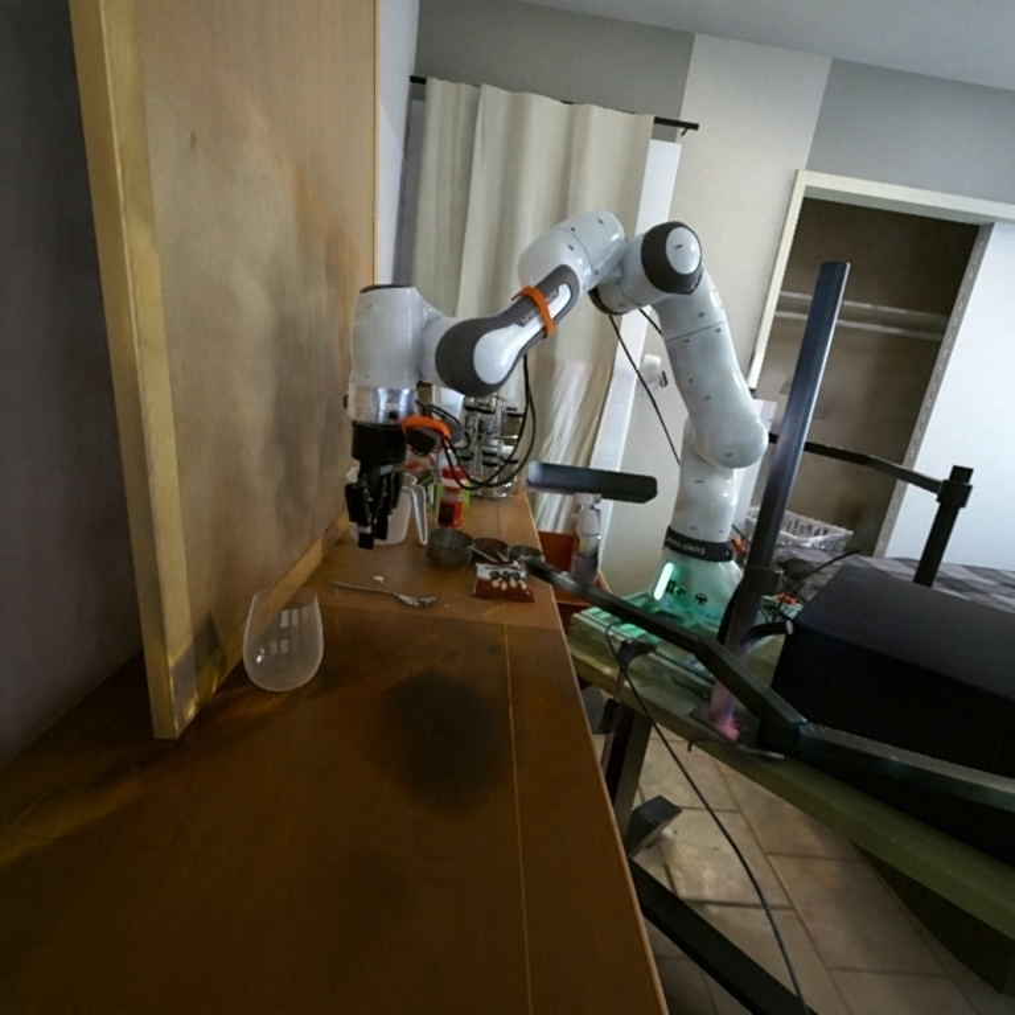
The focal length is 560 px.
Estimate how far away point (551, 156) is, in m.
1.968
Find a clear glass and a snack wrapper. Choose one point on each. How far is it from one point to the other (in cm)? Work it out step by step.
Clear glass: pixel (295, 611), depth ≈ 55.6 cm
Snack wrapper: pixel (505, 578), depth ≈ 89.1 cm
Gap across the image ≈ 20.9 cm
Depth gap = 89.1 - 55.6 = 33.5 cm
Straight-line distance = √(gap across the image² + depth gap²) = √(20.9² + 33.5²) = 39.5 cm
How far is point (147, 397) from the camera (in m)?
0.424
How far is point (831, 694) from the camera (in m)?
0.710
